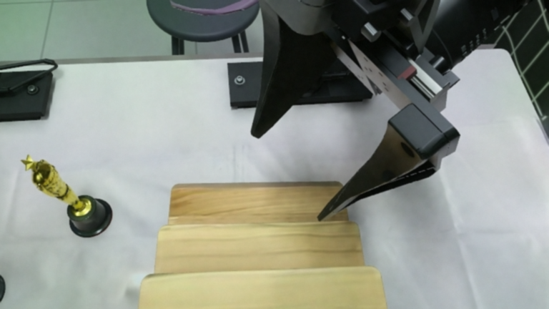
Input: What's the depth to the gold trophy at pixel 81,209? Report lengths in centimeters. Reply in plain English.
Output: It's roughly 44.5 cm from the lens.
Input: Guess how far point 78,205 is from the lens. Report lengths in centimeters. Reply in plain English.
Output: Roughly 43.7 cm from the viewpoint.
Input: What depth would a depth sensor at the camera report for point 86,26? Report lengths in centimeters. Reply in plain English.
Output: Maybe 164.3 cm.
